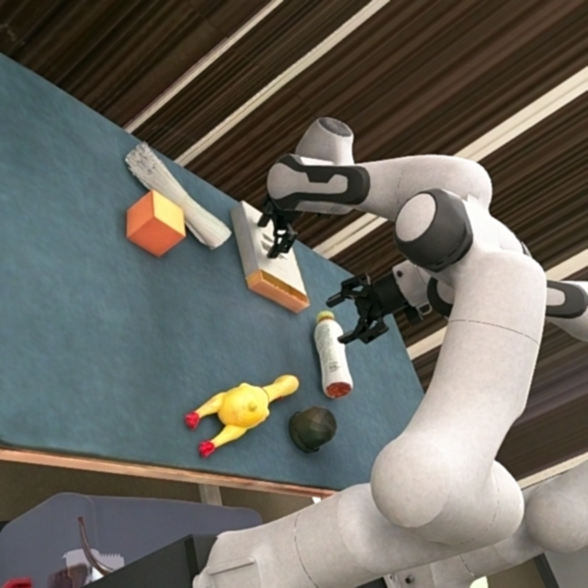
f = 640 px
the dark green dome at <309, 426> distance from viewpoint	1.17m.
depth diff the spot at pixel <349, 425> - the yellow rubber chicken at <254, 402>	0.40m.
which farther the spot at pixel <566, 427> or the white bottle at <337, 388>	The spot at pixel <566, 427>.
the spot at pixel <146, 226> range from camera	1.08m.
the spot at pixel <514, 540> camera depth	1.14m.
depth reading for the spot at pixel <326, 327>	1.46m.
the spot at pixel <298, 470> compared to the spot at pixel <157, 75>, nearer	The spot at pixel <298, 470>.
